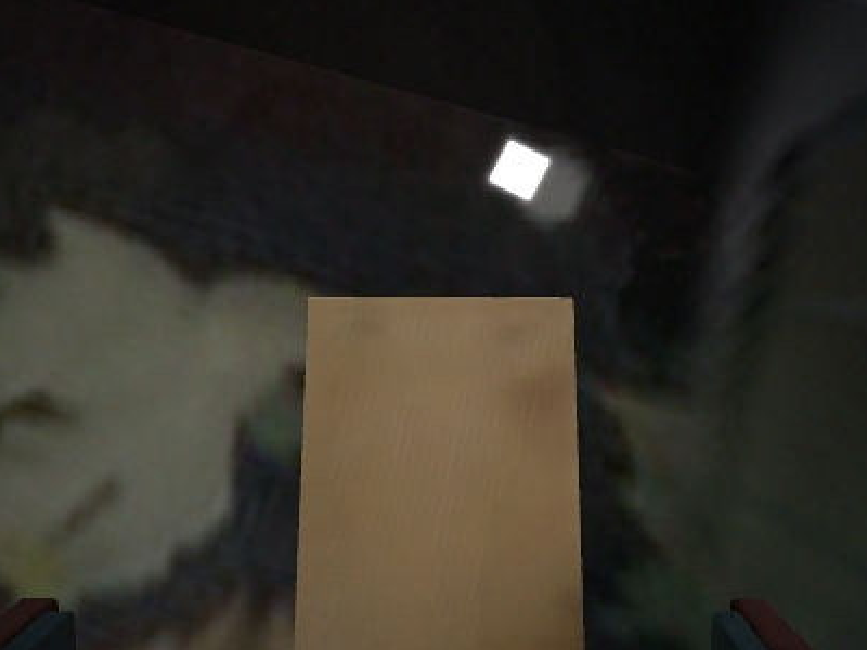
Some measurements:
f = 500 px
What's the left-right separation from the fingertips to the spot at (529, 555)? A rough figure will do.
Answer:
right: 2 cm
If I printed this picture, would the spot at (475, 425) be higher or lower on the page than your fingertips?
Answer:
higher
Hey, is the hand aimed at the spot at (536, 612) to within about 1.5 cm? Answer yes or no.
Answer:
no
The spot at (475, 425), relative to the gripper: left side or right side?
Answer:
right
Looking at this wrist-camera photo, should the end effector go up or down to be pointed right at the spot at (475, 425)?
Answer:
up
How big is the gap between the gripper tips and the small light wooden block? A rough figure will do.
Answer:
4 cm
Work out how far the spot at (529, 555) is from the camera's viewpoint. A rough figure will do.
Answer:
11 cm
